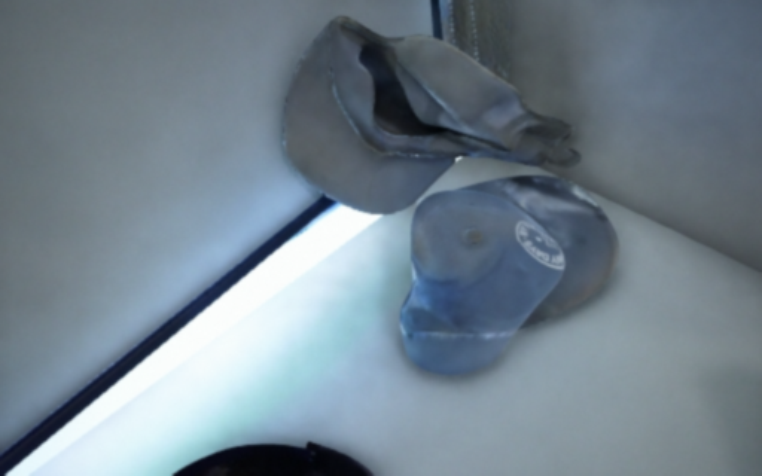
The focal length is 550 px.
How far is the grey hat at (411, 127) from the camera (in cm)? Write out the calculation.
True span ≈ 28.3 cm
Endpoints: (285, 98), (574, 165)
Span in the image = √((574 - 285)² + (165 - 98)²) = 297 px
Depth = focal length · true span / span in the image = 550 · 28.3 / 297 = 52.4 cm
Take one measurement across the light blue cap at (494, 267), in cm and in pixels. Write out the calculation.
True span ≈ 14.1 cm
Endpoints: (443, 190), (532, 324)
Span in the image = √((532 - 443)² + (324 - 190)²) = 161 px
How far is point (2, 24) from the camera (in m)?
0.301
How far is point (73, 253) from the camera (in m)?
0.385
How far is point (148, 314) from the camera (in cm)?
45.8
